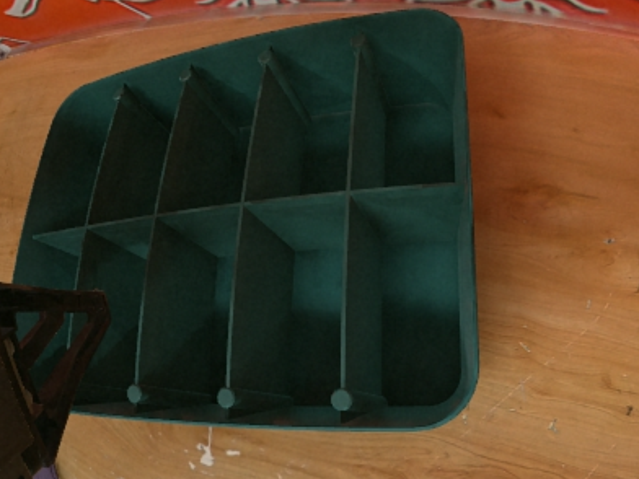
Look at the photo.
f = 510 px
How far off is pixel (313, 101) from whoever took this picture?
1. 3.5 inches
2. 14.1 inches
3. 7.0 inches
4. 1.7 inches
=> 2. 14.1 inches
What's the depth to the dark green compartment box seen at (206, 248)?
1. 7.5 inches
2. 13.5 inches
=> 2. 13.5 inches
I need the actual distance from pixel (279, 290) to the dark green compartment box seen at (206, 248), not the on-screen one.
1. 1.2 inches
2. 2.6 inches
3. 5.7 inches
4. 12.5 inches
=> 2. 2.6 inches
